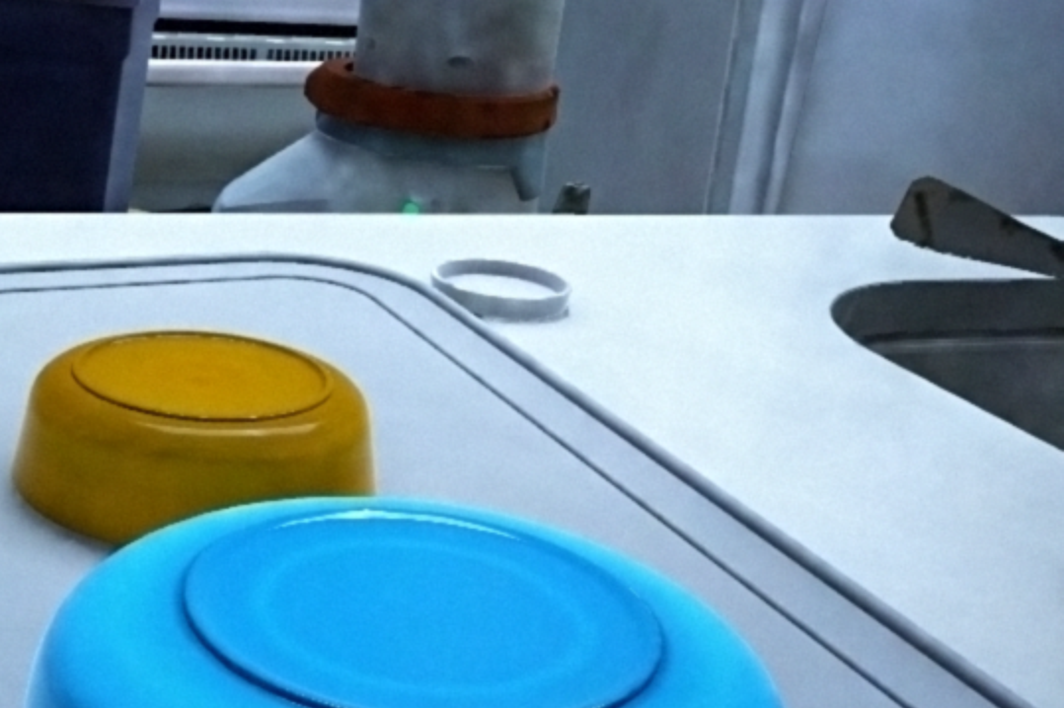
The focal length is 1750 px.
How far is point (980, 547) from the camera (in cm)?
38.8
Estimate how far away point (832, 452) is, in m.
0.44
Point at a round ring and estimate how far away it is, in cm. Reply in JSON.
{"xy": [518, 300], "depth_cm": 51.7}
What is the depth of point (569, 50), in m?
2.11
